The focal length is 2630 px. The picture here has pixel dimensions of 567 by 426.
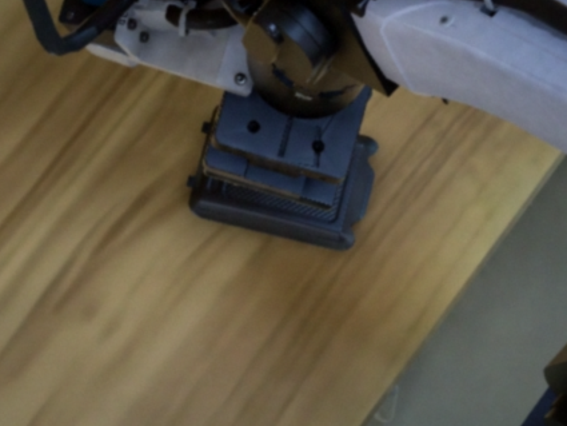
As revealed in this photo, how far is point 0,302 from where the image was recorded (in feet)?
4.352

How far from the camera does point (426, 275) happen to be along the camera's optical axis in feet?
4.366

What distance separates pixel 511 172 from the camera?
1348 mm

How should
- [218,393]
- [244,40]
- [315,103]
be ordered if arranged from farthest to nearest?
[218,393] > [315,103] > [244,40]

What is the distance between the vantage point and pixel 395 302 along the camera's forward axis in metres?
1.327

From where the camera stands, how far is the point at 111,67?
4.478 ft

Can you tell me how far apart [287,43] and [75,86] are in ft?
1.110

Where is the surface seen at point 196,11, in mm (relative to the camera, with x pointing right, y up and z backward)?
(-39, 91, -1184)

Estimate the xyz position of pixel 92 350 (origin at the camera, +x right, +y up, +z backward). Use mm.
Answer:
(-95, -69, -1319)

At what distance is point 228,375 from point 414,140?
156 millimetres

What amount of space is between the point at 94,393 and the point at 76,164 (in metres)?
0.120

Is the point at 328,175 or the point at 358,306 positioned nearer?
the point at 328,175

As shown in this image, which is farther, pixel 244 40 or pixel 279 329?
pixel 279 329

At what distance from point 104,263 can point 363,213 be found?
13.4 centimetres

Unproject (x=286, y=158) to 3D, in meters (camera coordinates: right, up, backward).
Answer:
(0.001, 0.025, -1.199)

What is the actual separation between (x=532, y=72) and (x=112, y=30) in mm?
297

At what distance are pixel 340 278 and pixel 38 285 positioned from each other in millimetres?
153

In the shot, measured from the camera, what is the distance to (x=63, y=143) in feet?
4.436

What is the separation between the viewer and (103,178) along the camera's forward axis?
134.6 cm

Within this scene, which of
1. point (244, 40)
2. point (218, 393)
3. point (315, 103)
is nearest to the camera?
point (244, 40)

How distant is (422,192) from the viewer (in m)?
1.344

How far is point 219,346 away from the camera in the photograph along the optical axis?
4.329 feet
